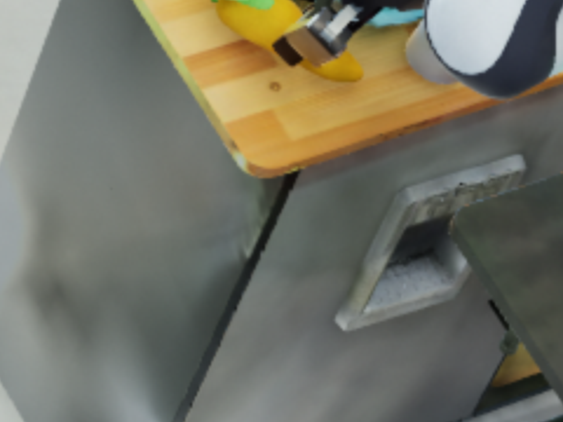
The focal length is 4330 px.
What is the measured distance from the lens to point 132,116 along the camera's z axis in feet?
10.48

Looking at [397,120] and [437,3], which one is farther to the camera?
[397,120]

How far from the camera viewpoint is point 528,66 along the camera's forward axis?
2.69 meters

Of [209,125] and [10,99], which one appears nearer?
[209,125]

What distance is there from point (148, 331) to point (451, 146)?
0.30m

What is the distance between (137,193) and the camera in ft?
10.57

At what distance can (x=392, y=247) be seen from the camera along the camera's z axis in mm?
3183

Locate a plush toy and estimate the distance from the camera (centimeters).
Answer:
[249,5], 298.7 centimeters

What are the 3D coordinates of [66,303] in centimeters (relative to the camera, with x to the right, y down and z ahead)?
(-16.7, 7.2, 337.0)

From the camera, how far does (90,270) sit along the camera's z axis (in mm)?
3321

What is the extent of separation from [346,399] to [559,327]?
2.083 ft

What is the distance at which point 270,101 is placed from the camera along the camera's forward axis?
300.8cm

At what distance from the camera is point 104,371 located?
10.986 feet

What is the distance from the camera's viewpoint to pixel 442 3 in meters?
2.71

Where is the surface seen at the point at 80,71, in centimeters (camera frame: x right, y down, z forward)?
(-15.0, -10.5, 324.4)

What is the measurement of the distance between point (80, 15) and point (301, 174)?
0.886ft

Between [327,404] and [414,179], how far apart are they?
1.037ft

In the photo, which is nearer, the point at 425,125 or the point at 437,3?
the point at 437,3
